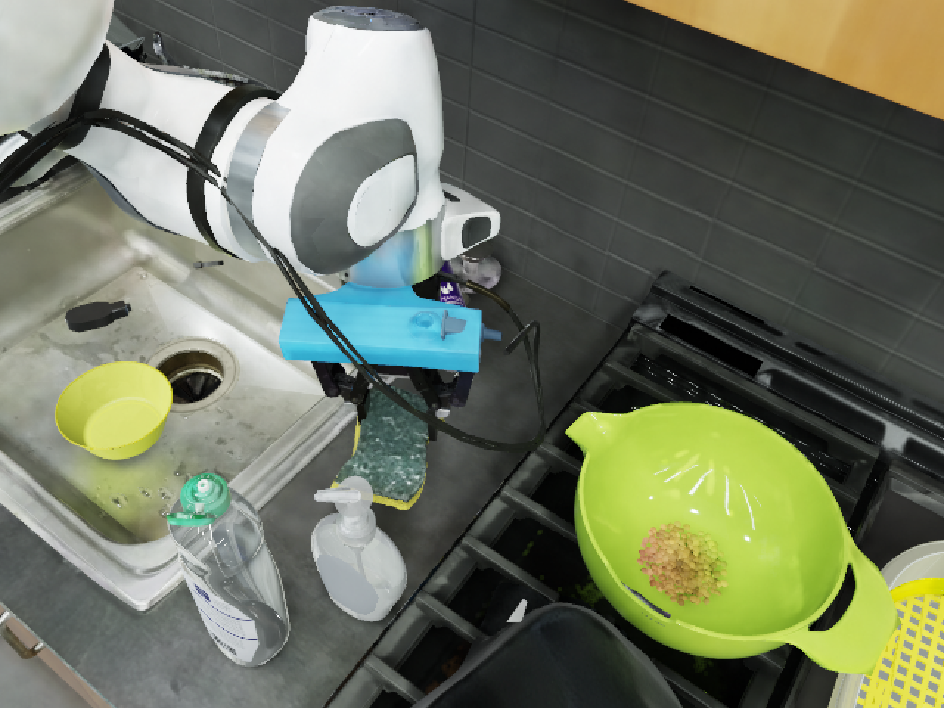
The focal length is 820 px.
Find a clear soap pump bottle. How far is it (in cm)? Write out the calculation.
Location: (344, 567)
Opposite edges: (317, 525), (395, 603)
Apparent size = √((395 − 317)² + (603 − 525)²) = 110 px
True size ≈ 9.0 cm
Distance from the camera = focal length × true size / apparent size = 820 × 9.0 / 110 = 67.1 cm
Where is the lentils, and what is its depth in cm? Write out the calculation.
Location: (673, 570)
Opposite edges: (649, 535), (716, 587)
Apparent size = √((716 − 649)² + (587 − 535)²) = 85 px
True size ≈ 6.2 cm
Distance from the camera = focal length × true size / apparent size = 820 × 6.2 / 85 = 59.8 cm
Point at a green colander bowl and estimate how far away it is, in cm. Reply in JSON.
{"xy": [776, 499], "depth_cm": 63.8}
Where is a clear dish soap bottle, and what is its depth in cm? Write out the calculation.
Location: (257, 617)
Opposite edges: (187, 584), (272, 554)
Apparent size = √((272 − 187)² + (584 − 554)²) = 90 px
True size ≈ 6.7 cm
Distance from the camera = focal length × true size / apparent size = 820 × 6.7 / 90 = 61.0 cm
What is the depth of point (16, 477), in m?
0.771
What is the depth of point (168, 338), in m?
1.073
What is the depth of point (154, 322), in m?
1.086
